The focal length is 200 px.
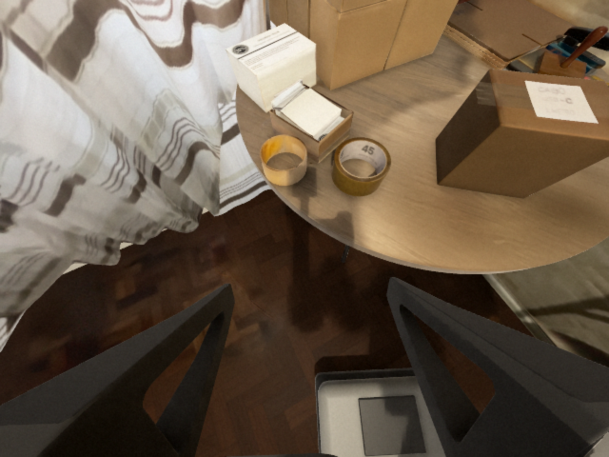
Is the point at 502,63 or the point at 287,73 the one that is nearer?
the point at 287,73

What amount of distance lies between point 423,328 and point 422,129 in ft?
3.076

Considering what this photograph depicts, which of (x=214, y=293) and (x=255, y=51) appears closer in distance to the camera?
(x=214, y=293)

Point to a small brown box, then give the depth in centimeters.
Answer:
[505, 110], 24.5 centimeters

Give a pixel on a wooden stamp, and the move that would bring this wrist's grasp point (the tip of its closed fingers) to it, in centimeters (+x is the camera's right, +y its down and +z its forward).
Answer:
(553, 60), offset (54.0, -40.1, 31.6)

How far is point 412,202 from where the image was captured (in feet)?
1.129

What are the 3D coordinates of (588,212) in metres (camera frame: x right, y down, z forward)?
(0.480, -0.027, 0.333)

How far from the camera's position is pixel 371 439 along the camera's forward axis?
64.5cm

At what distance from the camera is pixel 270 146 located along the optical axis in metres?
0.359

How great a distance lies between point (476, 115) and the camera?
0.285 meters

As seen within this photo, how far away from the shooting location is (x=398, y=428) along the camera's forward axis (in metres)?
0.654

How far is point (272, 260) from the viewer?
1.081m

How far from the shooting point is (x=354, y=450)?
64.1 centimetres

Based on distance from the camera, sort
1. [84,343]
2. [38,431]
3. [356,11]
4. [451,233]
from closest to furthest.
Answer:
[38,431], [451,233], [356,11], [84,343]

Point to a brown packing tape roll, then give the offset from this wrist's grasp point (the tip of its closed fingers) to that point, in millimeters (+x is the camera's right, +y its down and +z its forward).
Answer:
[348,186], offset (70, -106, 215)

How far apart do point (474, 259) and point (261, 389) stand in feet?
3.224

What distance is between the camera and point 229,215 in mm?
1185

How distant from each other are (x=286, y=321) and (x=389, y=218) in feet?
2.708

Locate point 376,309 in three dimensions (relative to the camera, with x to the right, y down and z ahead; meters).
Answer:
(0.359, 0.406, 0.982)

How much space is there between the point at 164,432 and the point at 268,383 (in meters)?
1.018
